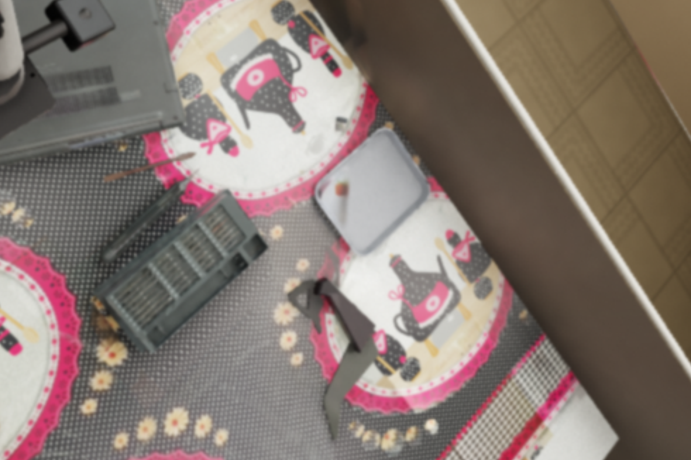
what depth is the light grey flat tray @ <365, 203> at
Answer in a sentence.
In this image, the depth of the light grey flat tray @ <365, 203> is roughly 93.0 cm.

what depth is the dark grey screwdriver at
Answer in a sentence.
In this image, the depth of the dark grey screwdriver is roughly 81.5 cm.

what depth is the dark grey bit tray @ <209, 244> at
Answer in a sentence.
In this image, the depth of the dark grey bit tray @ <209, 244> is roughly 80.5 cm.

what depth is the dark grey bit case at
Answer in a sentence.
In this image, the depth of the dark grey bit case is roughly 79.1 cm.

